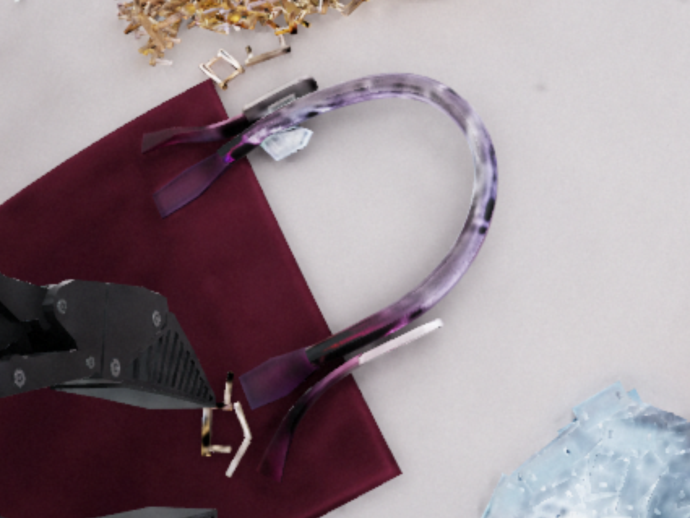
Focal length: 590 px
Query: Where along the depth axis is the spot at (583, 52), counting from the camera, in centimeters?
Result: around 27.4 centimeters
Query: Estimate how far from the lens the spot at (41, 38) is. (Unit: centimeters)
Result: around 34.2 centimeters
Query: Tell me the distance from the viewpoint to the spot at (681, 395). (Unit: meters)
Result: around 0.215 meters
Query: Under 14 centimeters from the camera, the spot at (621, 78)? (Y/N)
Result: N
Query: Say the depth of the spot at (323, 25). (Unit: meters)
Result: around 0.302 meters
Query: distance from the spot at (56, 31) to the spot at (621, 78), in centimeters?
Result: around 33.9 centimeters
